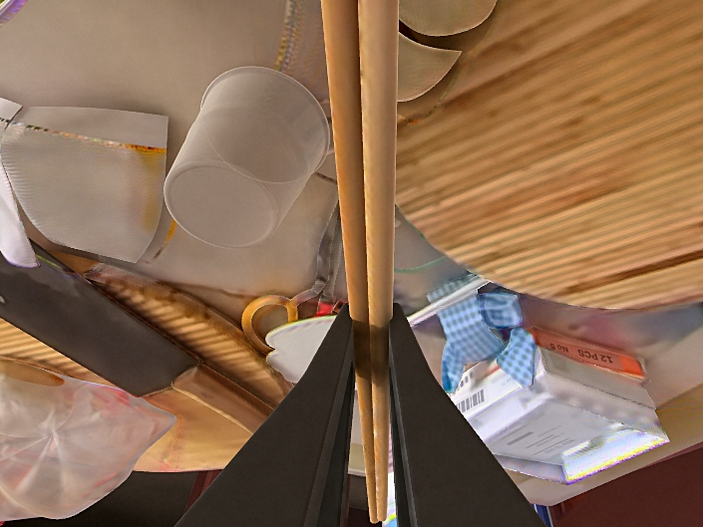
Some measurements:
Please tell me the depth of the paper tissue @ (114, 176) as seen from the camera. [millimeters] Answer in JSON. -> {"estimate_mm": 227}
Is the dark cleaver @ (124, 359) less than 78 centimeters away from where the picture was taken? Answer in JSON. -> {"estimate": true}
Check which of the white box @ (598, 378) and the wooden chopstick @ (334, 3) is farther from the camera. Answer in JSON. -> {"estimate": "white box"}
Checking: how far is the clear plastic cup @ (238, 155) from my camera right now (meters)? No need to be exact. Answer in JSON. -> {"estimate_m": 0.16}
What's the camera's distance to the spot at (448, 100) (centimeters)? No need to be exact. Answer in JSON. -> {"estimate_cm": 18}
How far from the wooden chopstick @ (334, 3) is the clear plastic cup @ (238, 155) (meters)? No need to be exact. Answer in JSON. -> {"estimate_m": 0.11}
